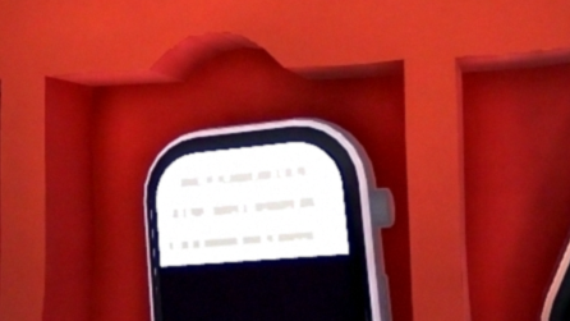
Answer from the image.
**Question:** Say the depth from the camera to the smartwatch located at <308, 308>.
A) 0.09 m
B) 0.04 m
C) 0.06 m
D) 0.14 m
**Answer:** D

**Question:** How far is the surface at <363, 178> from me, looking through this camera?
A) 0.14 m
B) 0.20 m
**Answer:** A

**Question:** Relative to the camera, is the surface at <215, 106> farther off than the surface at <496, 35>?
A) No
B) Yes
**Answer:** B

